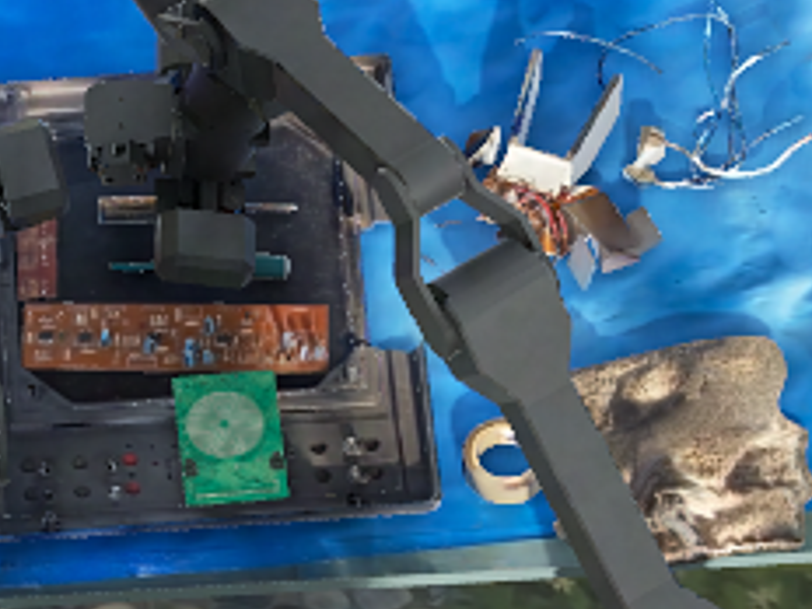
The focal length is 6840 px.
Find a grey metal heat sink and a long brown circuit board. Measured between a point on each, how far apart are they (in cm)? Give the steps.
Grey metal heat sink: pixel (603, 113), depth ≈ 449.7 cm
Long brown circuit board: pixel (190, 327), depth ≈ 445.4 cm
Gap across the image ≈ 30.9 cm
Depth gap = 449.7 - 445.4 = 4.3 cm
Distance = sqrt(gap across the image^2 + depth gap^2) = sqrt(30.9^2 + 4.3^2) = 31.2 cm
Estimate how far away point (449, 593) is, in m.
5.17
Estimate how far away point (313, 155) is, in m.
4.53
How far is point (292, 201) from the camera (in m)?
4.51
